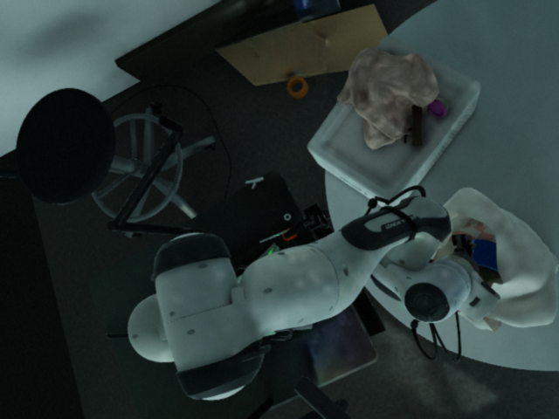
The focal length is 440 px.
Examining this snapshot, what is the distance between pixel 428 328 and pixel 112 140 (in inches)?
46.99

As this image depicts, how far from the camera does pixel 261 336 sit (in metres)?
0.57

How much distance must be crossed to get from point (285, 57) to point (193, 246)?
5.668 ft

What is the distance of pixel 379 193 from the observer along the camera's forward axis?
105.0cm

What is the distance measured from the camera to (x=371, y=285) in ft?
3.92

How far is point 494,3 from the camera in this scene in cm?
116.9

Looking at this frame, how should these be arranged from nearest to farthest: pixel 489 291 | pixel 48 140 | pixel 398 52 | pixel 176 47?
1. pixel 489 291
2. pixel 398 52
3. pixel 48 140
4. pixel 176 47

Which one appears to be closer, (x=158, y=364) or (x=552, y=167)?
(x=552, y=167)

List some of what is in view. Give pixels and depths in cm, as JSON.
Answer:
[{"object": "beige cloth", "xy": [382, 95], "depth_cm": 99.9}]

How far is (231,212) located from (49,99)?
2.819ft

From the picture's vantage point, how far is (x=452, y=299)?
0.72 meters

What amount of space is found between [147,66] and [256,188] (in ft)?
4.01

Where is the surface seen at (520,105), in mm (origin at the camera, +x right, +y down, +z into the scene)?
(615, -267, 1128)

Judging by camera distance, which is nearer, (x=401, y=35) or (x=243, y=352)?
(x=243, y=352)

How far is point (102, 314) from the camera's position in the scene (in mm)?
1457

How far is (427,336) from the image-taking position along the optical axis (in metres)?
1.14

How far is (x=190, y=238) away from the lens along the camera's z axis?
576mm

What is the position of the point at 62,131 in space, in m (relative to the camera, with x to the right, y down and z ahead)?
(-0.781, -0.281, 1.588)
